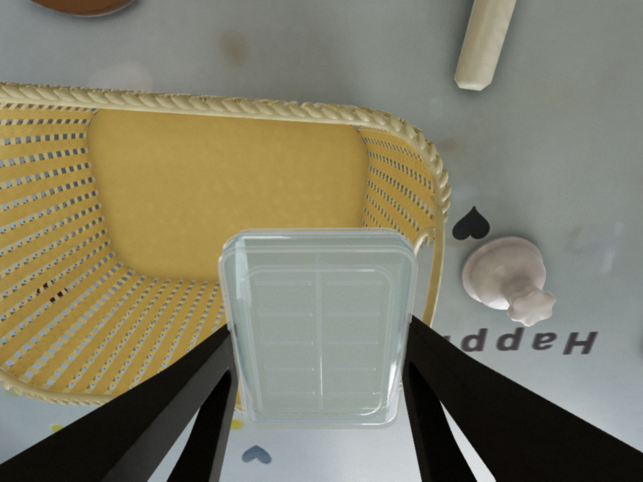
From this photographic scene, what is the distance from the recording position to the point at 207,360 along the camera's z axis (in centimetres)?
8.2

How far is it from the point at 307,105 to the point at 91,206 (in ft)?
0.556

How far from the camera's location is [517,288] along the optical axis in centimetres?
20.6

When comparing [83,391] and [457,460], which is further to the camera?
[83,391]

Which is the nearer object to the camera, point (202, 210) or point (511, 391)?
point (511, 391)

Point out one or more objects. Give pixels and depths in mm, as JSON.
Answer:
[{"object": "translucent plastic case", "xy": [305, 358], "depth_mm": 103}, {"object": "pinkish-white knob", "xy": [486, 278], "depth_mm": 219}, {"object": "yellow woven basket", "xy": [314, 174], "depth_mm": 206}]

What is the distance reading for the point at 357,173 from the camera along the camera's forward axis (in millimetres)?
206

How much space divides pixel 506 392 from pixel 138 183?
0.215 meters

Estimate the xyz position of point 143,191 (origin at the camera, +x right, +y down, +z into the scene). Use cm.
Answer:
(-10.9, -3.0, 21.2)

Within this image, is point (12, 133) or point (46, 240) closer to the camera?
point (12, 133)

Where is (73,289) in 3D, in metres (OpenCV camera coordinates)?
(-0.145, 0.028, 0.202)

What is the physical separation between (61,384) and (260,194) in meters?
0.141

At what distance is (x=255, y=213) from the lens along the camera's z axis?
21.8 centimetres

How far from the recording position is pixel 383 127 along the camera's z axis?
108mm

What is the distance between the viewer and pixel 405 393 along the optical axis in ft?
0.339

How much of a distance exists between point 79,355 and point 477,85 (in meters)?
0.249

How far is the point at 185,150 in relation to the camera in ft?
0.656

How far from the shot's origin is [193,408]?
75 mm
